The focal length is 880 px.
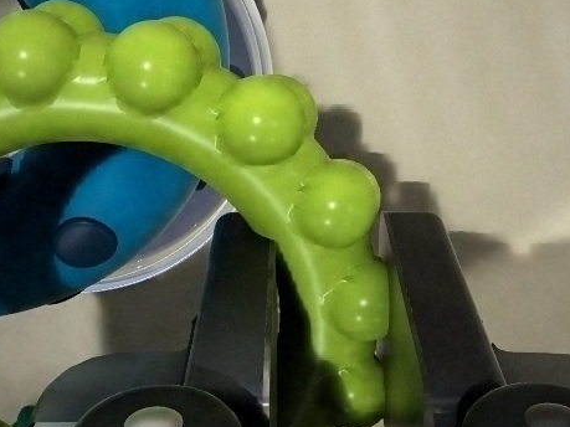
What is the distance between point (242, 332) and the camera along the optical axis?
7.5 cm

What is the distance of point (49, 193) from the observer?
0.138m

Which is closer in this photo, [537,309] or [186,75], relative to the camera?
[186,75]

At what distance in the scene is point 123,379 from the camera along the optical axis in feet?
0.241

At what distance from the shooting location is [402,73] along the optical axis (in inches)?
6.92

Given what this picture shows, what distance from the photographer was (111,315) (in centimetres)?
20.1

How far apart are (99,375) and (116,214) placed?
0.066 meters

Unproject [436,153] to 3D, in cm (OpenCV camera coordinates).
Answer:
(3.1, -1.3, 18.2)

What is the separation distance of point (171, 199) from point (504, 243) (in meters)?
0.083

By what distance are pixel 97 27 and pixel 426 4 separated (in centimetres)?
9.6

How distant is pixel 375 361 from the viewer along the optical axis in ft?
0.323

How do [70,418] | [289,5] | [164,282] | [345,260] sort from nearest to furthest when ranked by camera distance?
[70,418], [345,260], [289,5], [164,282]

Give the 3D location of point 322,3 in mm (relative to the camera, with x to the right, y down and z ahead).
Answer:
(7, -41, 170)

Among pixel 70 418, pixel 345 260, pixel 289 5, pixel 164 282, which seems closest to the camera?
pixel 70 418

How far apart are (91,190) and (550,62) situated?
0.095 m

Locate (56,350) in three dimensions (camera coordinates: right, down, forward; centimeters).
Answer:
(-5.3, 3.2, 20.5)

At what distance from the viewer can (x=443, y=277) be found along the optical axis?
0.272 feet

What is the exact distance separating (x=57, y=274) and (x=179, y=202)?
0.023 metres

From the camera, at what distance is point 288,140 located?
85 mm

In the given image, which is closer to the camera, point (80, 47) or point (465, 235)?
point (80, 47)

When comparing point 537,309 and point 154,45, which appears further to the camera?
point 537,309

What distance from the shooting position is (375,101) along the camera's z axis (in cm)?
17.8

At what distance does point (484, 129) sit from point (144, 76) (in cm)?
11.2
